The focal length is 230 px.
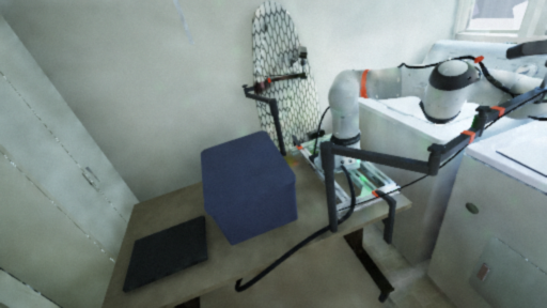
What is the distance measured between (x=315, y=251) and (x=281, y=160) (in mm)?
1017

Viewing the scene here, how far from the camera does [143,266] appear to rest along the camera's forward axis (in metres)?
0.845

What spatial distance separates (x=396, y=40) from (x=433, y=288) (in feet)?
4.924

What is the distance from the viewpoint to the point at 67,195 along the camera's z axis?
0.931 m

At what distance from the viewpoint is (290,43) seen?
1.204m

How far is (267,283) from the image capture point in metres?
1.495

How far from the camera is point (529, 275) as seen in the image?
78.3cm

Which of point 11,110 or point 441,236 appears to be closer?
point 11,110

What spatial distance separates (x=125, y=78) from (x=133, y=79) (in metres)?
0.033

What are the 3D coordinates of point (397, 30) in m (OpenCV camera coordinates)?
(0.778, -0.772, 1.422)

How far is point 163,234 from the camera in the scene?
955mm

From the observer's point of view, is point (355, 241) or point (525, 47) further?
point (355, 241)

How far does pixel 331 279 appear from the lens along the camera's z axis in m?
1.438

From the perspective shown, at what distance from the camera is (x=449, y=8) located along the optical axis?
144.7 cm

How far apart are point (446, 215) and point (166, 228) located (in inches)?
50.53

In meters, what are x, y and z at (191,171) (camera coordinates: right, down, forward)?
(-0.537, 0.116, 1.494)

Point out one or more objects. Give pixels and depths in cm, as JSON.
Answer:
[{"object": "black rectangular slab", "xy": [173, 248], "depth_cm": 88.6}]
